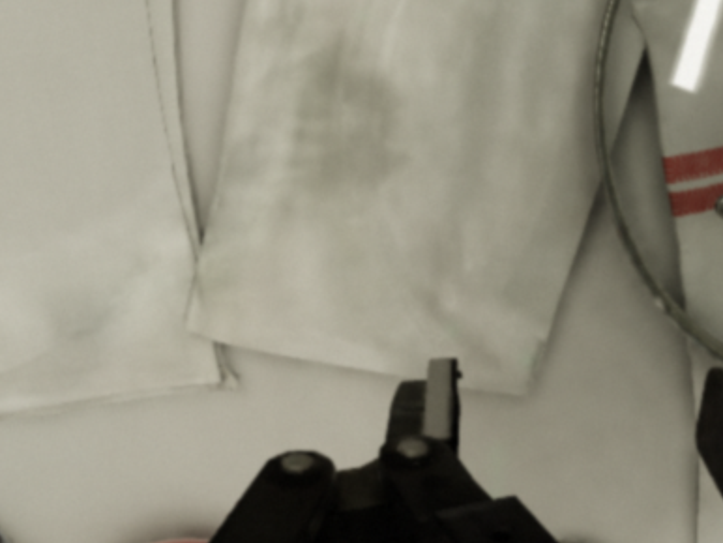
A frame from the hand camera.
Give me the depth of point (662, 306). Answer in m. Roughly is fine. Approximately 0.26 metres
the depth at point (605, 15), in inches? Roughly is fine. Approximately 9 inches
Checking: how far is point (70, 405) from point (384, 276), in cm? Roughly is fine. Approximately 17 centimetres
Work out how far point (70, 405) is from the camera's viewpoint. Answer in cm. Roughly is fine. Approximately 33 centimetres
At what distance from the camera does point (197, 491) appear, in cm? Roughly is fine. Approximately 34 centimetres
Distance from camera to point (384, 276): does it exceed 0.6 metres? Nope
